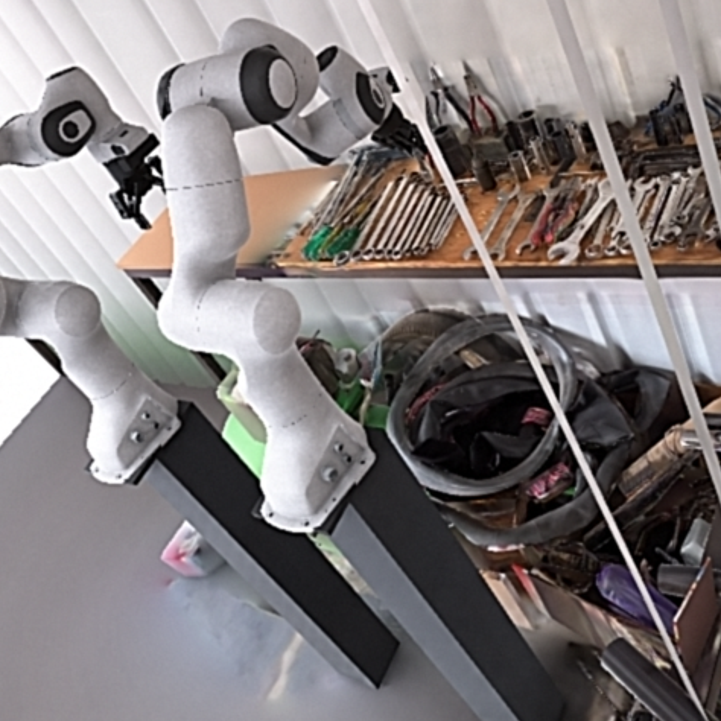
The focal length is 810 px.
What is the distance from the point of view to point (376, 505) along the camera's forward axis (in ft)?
4.541

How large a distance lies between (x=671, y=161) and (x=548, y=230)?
0.269m

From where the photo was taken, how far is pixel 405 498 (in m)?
1.449

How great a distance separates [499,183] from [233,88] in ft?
2.624

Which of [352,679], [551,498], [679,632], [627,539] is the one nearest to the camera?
[679,632]

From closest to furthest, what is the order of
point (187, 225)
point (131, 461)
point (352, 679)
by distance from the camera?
1. point (187, 225)
2. point (131, 461)
3. point (352, 679)

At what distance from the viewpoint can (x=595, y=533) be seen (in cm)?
200.3

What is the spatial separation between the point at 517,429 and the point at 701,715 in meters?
1.359

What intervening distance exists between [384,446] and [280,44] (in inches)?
26.31

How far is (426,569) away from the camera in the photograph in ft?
4.972

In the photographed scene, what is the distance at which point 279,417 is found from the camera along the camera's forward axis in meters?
1.253

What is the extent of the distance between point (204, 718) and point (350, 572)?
0.605 m

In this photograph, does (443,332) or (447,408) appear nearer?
(447,408)

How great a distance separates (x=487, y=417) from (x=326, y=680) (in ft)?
2.923

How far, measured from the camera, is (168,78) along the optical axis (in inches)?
45.72

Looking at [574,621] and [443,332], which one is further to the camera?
[443,332]

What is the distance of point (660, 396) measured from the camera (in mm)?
2115

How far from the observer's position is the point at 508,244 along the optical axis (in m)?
1.581

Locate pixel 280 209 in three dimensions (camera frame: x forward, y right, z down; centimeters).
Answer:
(213.6, -21.2, -40.2)

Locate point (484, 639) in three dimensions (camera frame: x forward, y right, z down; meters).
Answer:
(1.699, 0.255, 0.574)

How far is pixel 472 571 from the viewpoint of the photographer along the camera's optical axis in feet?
5.399

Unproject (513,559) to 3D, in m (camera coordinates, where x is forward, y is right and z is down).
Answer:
(2.368, 0.440, 0.570)

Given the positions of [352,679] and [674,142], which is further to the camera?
[352,679]
